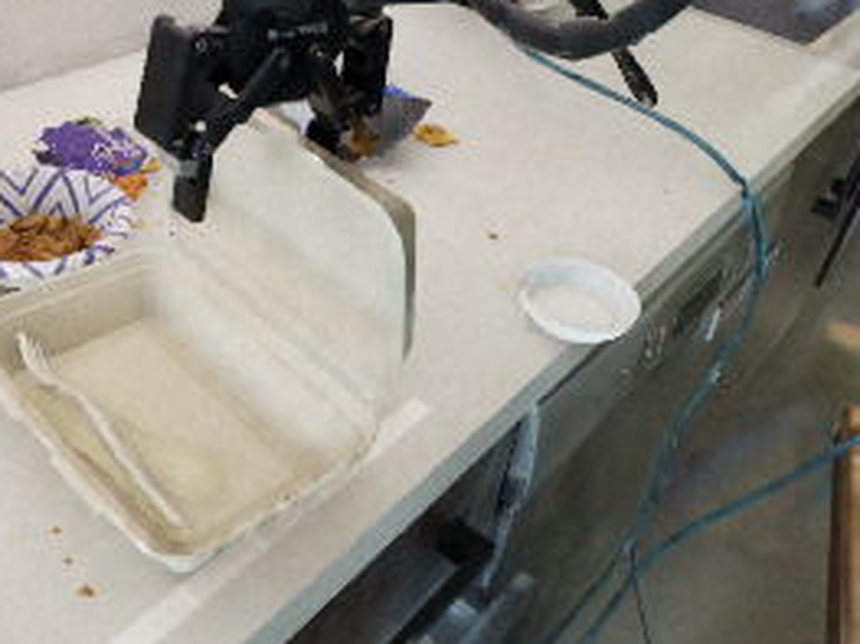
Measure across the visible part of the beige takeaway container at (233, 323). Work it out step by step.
Actual size ≈ 22.5 cm
Endpoints: (63, 476), (385, 188)
Size in pixels = sqrt((385 - 63)^2 + (476 - 188)^2) = 432 px
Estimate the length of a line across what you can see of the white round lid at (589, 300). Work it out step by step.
Actual size ≈ 9.0 cm
Endpoints: (519, 300), (636, 300)
Size in pixels = 636 - 519 = 117 px
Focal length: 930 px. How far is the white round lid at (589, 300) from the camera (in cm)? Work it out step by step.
Distance = focal length * actual size / size in pixels = 930 * 9.0 / 117 = 71.5 cm
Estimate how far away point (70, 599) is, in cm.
47.4
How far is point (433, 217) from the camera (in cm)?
81.0
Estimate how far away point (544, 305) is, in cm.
71.9
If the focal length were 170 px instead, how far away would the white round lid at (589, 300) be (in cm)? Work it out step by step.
Distance = focal length * actual size / size in pixels = 170 * 9.0 / 117 = 13.1 cm
